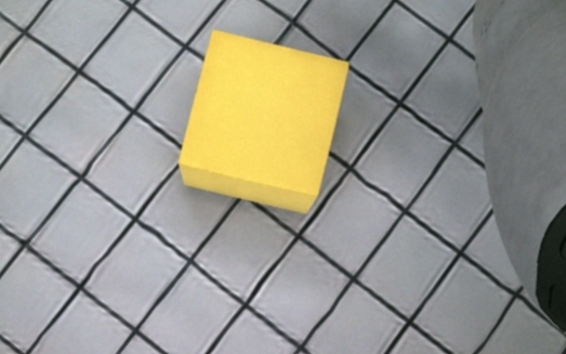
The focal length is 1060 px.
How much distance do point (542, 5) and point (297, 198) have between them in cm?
22.6

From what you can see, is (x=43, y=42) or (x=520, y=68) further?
(x=43, y=42)

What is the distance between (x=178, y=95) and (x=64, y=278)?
11.9cm

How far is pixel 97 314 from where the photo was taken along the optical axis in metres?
0.571

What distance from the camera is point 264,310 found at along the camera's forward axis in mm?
576

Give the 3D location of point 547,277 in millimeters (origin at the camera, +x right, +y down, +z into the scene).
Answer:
(65, 25, 265)

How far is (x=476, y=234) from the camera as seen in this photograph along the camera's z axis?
59.0 centimetres

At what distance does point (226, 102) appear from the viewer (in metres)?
0.524

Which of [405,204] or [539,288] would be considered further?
[405,204]

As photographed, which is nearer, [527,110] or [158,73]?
[527,110]

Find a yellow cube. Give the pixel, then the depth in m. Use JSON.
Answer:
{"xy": [272, 134], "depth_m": 0.523}

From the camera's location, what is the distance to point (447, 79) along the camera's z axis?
0.604 m

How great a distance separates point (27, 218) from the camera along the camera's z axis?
0.578 metres

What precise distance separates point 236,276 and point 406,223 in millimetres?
98

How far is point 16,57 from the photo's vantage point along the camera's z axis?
1.950 feet

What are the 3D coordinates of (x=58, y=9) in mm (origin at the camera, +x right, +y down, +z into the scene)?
(-127, -95, 600)

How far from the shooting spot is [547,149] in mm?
265

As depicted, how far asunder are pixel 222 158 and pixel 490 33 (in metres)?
0.195
